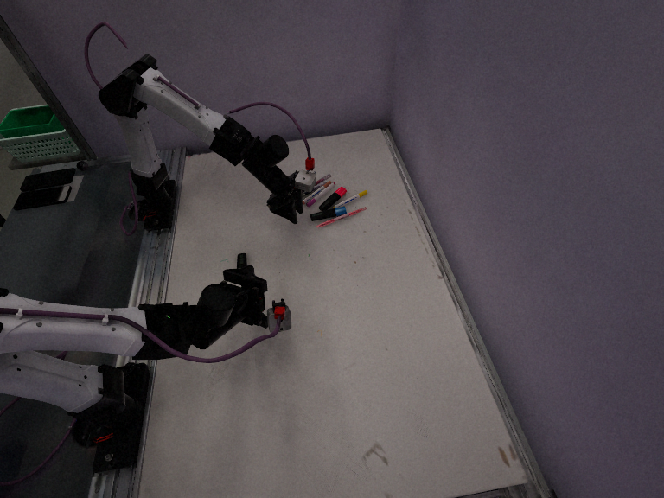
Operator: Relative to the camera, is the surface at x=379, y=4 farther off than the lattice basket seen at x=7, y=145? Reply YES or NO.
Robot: NO.
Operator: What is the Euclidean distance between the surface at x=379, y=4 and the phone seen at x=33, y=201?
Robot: 121.6 centimetres.
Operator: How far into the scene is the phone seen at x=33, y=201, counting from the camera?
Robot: 115.6 centimetres.
